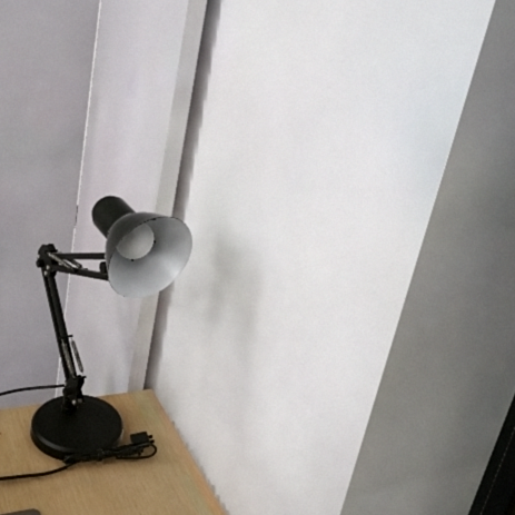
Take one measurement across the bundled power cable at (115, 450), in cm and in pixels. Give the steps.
Actual size ≈ 13.6 cm
Endpoints: (62, 461), (152, 443)
Size in pixels = √((152 − 62)² + (461 − 443)²) = 92 px
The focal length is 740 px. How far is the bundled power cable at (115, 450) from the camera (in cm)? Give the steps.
Distance = focal length × actual size ÷ size in pixels = 740 × 13.6 ÷ 92 = 109.4 cm
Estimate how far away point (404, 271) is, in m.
0.75
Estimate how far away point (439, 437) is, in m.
0.88
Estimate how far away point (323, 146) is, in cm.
87.4
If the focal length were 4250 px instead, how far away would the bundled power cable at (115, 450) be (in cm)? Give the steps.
Distance = focal length × actual size ÷ size in pixels = 4250 × 13.6 ÷ 92 = 628.3 cm
